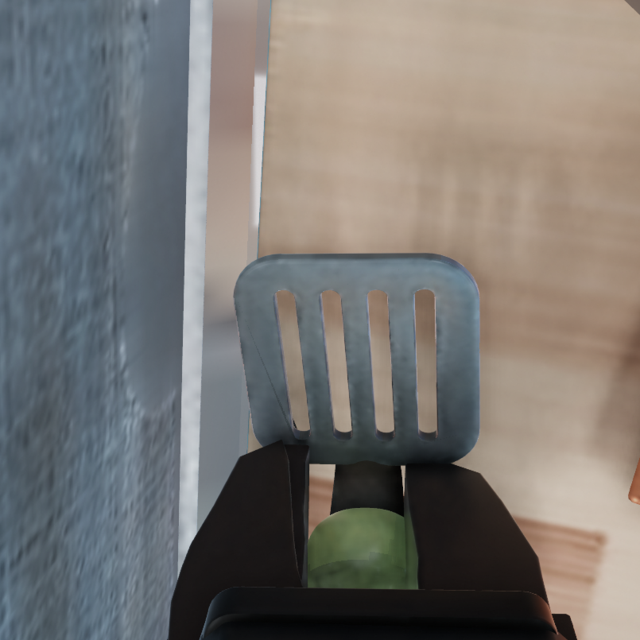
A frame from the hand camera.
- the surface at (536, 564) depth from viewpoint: 115mm
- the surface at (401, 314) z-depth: 127mm
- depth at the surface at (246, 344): 133mm
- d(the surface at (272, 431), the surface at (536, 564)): 44mm
